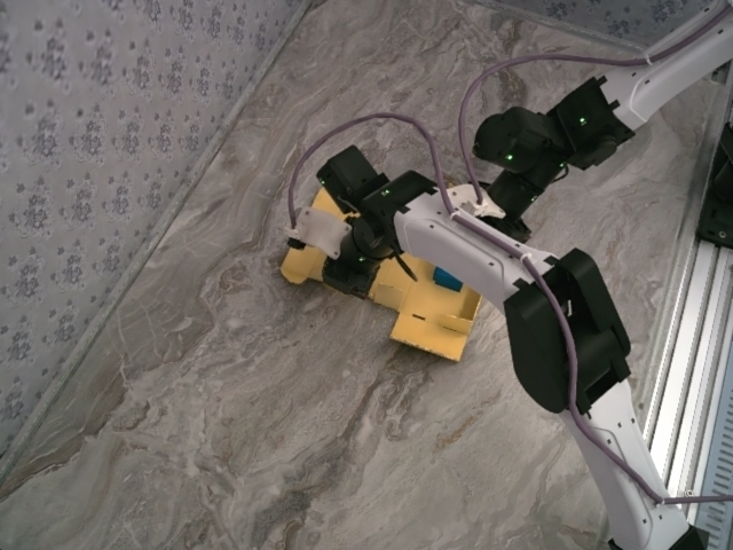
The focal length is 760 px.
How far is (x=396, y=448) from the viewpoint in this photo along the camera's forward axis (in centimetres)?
97.1

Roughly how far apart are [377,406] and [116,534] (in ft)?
1.163

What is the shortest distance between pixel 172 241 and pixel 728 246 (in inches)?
32.09

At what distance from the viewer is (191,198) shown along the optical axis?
115.4 centimetres

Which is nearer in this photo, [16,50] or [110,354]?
[16,50]

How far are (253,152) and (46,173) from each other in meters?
0.392

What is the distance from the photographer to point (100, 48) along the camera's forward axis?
2.869 feet

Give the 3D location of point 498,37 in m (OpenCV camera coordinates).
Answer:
(0.230, -0.414, 1.326)

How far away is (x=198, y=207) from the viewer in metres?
1.146

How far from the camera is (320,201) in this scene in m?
1.142

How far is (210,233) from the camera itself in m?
1.124

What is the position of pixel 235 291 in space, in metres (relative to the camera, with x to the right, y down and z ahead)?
(-0.185, 0.023, 1.077)

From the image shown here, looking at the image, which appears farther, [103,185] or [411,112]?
[411,112]

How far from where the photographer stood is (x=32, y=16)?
29.71 inches

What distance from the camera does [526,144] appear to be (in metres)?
0.891

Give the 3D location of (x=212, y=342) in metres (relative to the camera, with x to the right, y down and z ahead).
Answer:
(-0.210, 0.091, 1.039)

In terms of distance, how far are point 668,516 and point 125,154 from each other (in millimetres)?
774

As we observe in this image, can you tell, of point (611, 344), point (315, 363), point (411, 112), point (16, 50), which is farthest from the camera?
point (411, 112)

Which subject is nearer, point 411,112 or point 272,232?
point 272,232

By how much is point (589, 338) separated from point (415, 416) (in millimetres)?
358

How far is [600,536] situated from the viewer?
3.021ft

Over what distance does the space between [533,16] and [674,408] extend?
78.2 centimetres

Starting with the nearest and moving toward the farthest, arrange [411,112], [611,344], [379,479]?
[611,344] < [379,479] < [411,112]
